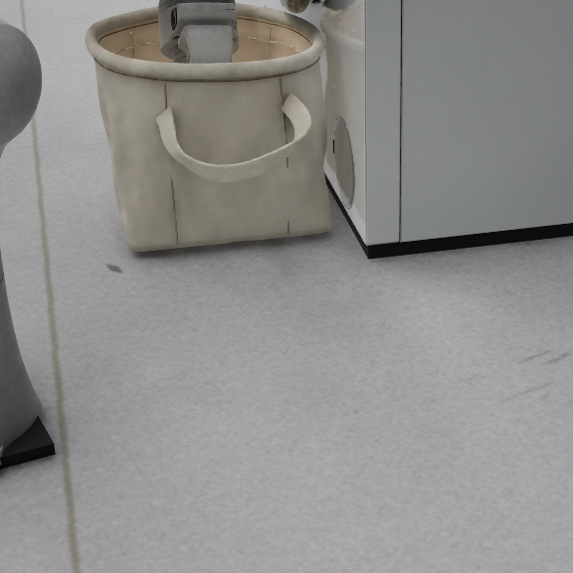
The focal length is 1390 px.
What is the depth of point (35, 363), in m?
1.336
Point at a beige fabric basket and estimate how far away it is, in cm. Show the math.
Position in the image: (228, 123)
Opposite edges: (106, 133), (325, 111)
Size in pixels = √((325 - 106)² + (133 - 111)²) = 220 px
Actual size ≈ 24.0 cm
Distance = focal length · actual size / size in pixels = 1390 · 24.0 / 220 = 151.6 cm
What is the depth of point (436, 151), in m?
1.485
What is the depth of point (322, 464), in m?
1.186
